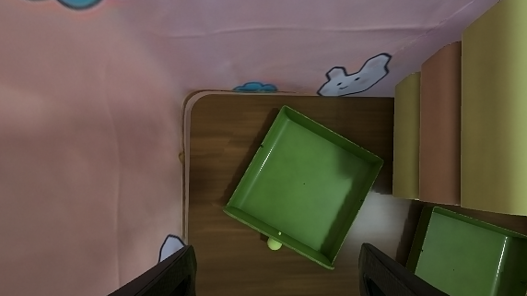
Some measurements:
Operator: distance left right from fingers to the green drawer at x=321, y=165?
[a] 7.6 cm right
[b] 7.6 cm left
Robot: a
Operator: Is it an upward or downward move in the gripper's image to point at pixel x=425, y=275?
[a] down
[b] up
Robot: a
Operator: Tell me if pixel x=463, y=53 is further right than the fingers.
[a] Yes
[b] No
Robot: a
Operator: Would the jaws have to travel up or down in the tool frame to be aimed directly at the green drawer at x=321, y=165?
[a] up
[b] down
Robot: b
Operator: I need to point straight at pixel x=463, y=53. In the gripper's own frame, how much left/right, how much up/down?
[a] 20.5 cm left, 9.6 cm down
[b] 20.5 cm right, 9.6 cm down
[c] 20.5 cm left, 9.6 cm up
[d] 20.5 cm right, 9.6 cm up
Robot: d
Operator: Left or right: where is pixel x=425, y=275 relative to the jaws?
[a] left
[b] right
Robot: b
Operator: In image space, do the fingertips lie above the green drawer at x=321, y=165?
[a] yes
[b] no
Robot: b
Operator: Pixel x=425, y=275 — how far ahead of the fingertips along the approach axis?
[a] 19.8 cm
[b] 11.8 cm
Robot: a
